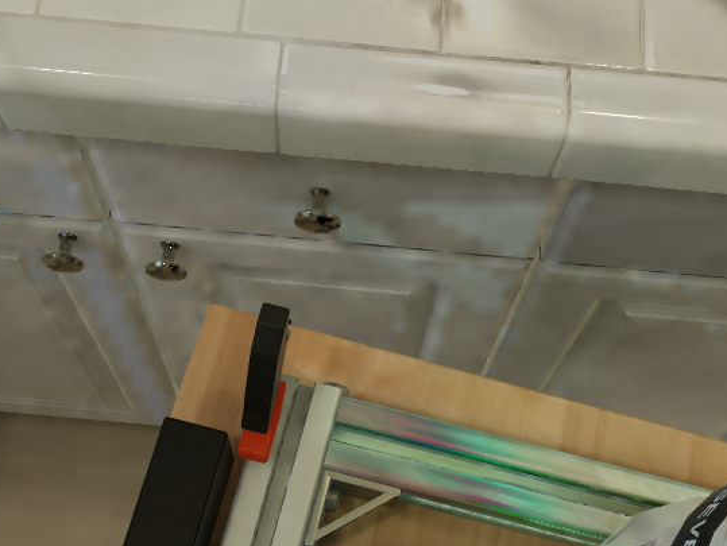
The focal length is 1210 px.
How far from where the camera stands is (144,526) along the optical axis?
56.2 cm

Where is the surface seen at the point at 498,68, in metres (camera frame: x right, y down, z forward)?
(0.074, -0.113, 0.666)

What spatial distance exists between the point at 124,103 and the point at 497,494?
0.290 metres

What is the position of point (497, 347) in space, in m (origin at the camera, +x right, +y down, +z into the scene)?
(0.118, 0.066, 1.071)

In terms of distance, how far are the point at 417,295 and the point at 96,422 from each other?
0.710 metres

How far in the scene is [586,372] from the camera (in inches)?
43.13

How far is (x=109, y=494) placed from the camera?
149.9 cm

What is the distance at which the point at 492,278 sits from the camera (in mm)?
897

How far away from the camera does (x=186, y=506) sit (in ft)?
1.858

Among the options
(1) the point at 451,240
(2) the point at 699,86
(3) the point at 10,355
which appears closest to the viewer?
(2) the point at 699,86

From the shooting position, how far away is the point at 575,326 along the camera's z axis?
3.221ft

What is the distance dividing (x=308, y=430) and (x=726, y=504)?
0.221 metres

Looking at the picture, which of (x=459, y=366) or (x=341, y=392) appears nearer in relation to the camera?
(x=341, y=392)

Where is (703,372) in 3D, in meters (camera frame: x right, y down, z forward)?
(0.300, 0.088, 1.067)

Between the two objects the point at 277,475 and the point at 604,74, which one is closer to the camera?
the point at 277,475

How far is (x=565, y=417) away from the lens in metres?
0.644

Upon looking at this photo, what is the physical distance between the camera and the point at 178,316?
1040 millimetres

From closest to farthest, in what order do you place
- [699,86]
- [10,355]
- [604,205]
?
[699,86] → [604,205] → [10,355]

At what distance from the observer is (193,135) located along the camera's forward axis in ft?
2.274

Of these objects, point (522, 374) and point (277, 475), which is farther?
point (522, 374)

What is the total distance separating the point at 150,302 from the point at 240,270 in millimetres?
120

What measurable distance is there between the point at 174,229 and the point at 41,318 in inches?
10.47

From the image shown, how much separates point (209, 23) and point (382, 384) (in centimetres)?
22.1
